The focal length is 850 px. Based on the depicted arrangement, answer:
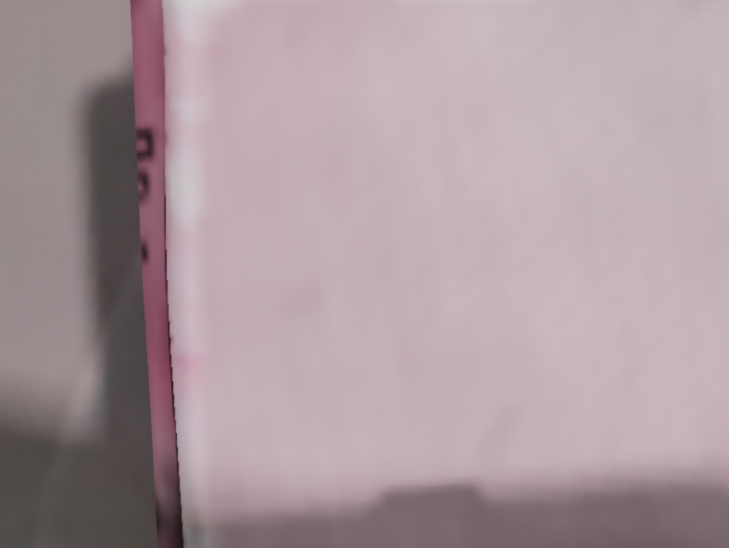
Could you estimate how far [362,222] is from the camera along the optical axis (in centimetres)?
12.0

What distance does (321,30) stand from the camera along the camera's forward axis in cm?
11.5

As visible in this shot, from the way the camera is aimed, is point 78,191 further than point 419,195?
Yes

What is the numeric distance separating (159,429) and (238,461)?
0.045 ft

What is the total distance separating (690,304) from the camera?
13.4 cm

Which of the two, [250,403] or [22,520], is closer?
[250,403]

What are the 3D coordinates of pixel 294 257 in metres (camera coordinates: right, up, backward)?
(-0.010, 0.002, -0.119)

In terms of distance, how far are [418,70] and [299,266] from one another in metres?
0.03

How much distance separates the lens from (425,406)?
5.02 inches

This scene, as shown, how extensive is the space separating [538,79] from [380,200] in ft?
0.10

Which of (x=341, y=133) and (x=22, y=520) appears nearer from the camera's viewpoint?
(x=341, y=133)

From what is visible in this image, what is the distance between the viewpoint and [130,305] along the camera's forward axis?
0.24 meters

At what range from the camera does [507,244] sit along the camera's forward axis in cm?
12.5

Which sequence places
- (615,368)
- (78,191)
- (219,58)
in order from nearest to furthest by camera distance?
1. (219,58)
2. (615,368)
3. (78,191)

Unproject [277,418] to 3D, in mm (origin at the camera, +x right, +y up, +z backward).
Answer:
(-12, -21, -123)

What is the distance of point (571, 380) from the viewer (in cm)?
13.1

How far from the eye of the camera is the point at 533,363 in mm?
129

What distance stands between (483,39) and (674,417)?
67 millimetres

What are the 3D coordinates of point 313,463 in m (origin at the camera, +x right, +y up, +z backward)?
(-0.007, -0.028, -0.125)

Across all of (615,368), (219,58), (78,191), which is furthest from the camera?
(78,191)

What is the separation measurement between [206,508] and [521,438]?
0.05 meters

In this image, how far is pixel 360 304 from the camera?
123mm

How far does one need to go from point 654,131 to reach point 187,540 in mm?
92
